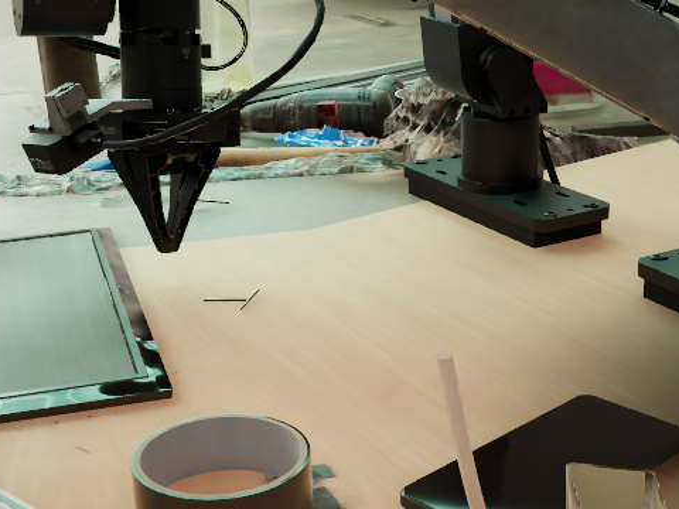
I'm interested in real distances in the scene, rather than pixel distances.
Can you estimate how far the point at (500, 112) is from the point at (507, 224)? No need to be exact. Spell it out.
nine centimetres
How far away from the viewer does the thin whitish strip @ (461, 439) sit? No need to be exact. Spell it out.
twenty-nine centimetres
How far off is the blue packet @ (311, 137) from whoever took this picture? No need to be exact. Spell it out.
one hundred thirty-one centimetres
Depth reading at the point at (507, 224)? No need to be exact. Spell it out.
ninety-seven centimetres
How far away from the viewer does the point at (184, 159) sit? No need to be exact. Spell it out.
eighty-nine centimetres
please estimate depth for the point at (500, 112)
No need to be exact. Spell it out.
ninety-seven centimetres
What distance separates the point at (208, 501) from the camera? No need to be exact. Spell it out.
fifty-five centimetres
